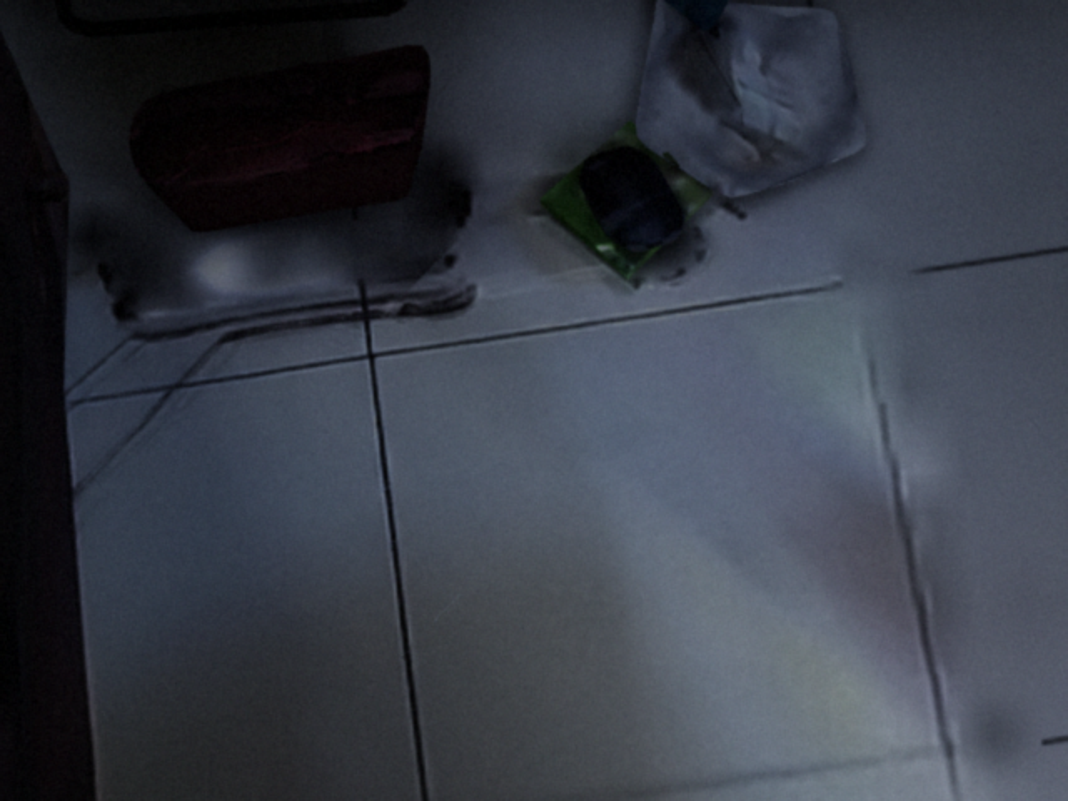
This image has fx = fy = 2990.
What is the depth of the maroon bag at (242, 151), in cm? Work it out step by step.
True span ≈ 23.3 cm
Endpoints: (136, 171), (425, 118)
Apparent span = √((425 - 136)² + (171 - 118)²) = 294 px
Depth = focal length × true span / apparent span = 2990 × 23.3 / 294 = 237.0 cm
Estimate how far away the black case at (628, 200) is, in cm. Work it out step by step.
True span ≈ 6.4 cm
Endpoints: (595, 217), (666, 182)
Apparent span = √((666 - 595)² + (217 - 182)²) = 79 px
Depth = focal length × true span / apparent span = 2990 × 6.4 / 79 = 242.2 cm
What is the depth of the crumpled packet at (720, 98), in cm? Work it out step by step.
True span ≈ 18.0 cm
Endpoints: (639, 97), (858, 102)
Apparent span = √((858 - 639)² + (102 - 97)²) = 219 px
Depth = focal length × true span / apparent span = 2990 × 18.0 / 219 = 245.8 cm
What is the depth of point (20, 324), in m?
2.266
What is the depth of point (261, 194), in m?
2.402
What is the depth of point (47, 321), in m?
2.362
